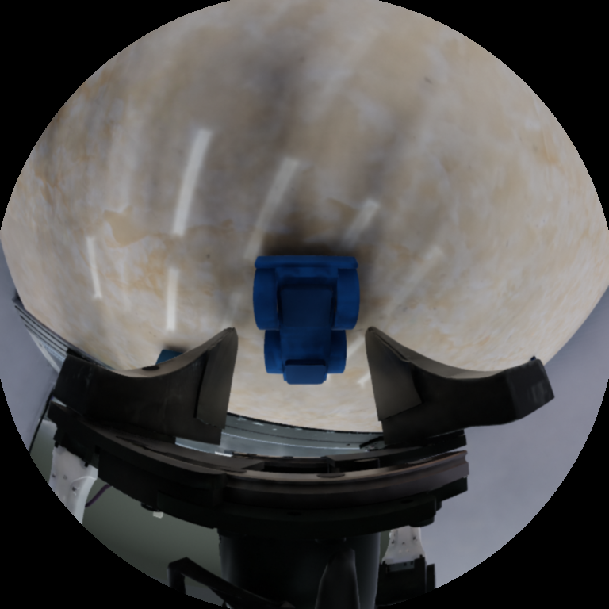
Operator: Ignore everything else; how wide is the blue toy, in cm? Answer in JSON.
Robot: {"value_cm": 5.4}
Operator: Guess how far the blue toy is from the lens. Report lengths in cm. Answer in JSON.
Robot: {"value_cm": 13.3}
